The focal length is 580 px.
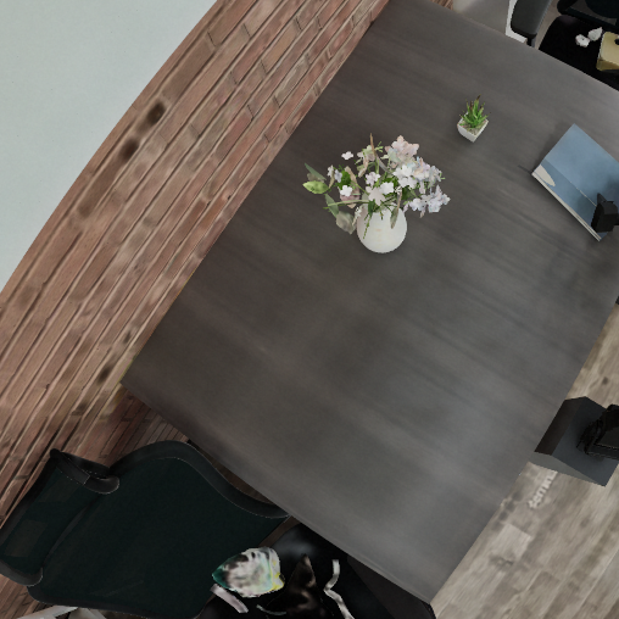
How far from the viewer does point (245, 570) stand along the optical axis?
4.391 ft

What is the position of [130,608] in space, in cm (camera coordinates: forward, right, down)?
(125.0, -42.4, 73.9)

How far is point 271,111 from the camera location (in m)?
1.188

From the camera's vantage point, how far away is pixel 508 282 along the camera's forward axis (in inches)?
46.36

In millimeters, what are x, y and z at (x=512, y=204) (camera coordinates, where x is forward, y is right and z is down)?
(1207, 446, -223)

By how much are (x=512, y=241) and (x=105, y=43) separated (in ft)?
3.077

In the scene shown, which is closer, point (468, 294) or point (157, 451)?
point (157, 451)

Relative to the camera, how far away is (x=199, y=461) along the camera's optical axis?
1.136m

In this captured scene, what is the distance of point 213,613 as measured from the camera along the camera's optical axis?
4.789 feet

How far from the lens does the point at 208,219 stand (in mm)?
1227

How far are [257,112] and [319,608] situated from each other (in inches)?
47.95

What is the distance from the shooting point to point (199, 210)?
1170 millimetres

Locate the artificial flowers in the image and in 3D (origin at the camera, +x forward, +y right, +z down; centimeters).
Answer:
(316,183), at (102.9, 1.2, -22.7)

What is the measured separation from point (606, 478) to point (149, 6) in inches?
45.55

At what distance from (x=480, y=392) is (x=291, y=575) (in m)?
0.715

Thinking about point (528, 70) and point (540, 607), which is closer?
point (528, 70)

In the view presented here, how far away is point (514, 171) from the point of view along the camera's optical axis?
4.001 ft

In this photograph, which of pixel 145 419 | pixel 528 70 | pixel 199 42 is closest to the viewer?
pixel 199 42
